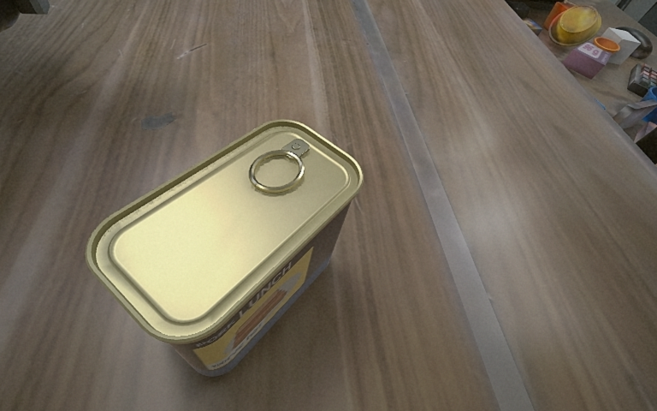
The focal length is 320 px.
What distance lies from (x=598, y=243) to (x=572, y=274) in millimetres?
47

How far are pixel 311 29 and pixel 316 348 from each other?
34.9 cm

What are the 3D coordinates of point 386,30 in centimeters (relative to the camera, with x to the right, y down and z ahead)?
(7.3, -22.1, 40.6)

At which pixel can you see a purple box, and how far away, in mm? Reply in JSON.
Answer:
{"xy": [577, 60], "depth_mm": 719}

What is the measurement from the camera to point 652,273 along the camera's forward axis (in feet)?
0.795

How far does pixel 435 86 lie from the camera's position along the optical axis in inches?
13.69

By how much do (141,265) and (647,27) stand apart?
5.732ft

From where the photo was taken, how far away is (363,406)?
161 mm

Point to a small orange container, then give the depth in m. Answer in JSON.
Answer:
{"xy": [609, 47], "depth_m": 0.772}

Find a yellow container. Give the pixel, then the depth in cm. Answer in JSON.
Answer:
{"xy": [577, 22], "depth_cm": 74.8}

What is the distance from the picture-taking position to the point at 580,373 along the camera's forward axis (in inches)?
7.43

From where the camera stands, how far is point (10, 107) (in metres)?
0.236

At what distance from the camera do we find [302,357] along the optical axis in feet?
0.557

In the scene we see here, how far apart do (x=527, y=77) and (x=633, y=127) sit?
42.9cm

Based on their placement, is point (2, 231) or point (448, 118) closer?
point (2, 231)

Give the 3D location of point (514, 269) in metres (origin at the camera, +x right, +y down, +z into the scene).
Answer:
(0.130, 0.045, 0.224)

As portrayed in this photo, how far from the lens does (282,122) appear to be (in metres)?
0.152

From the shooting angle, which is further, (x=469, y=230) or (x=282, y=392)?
(x=469, y=230)

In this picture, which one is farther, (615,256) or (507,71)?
(507,71)

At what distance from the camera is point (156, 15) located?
340 millimetres
